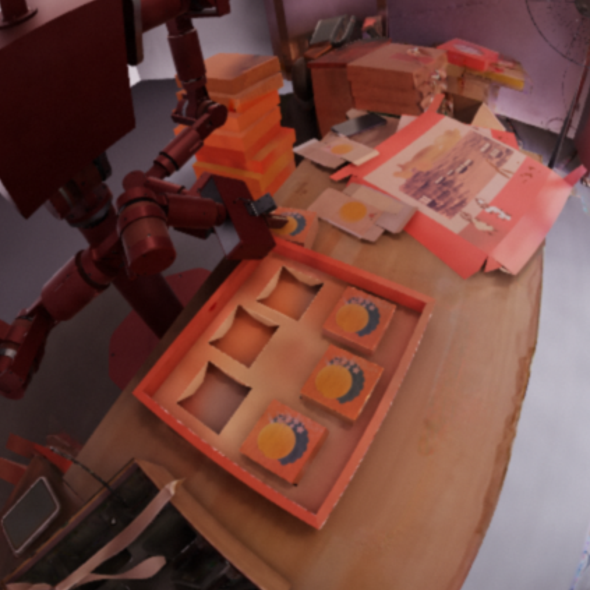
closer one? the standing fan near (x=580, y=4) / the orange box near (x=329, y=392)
orange box
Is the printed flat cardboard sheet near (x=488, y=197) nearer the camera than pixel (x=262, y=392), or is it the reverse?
pixel (x=262, y=392)
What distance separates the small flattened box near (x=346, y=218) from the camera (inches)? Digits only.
27.9
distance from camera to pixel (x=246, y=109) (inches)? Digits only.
53.5
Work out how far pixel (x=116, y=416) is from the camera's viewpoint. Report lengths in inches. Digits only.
20.8
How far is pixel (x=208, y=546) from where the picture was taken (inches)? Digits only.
14.1
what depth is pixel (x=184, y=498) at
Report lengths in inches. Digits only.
16.1
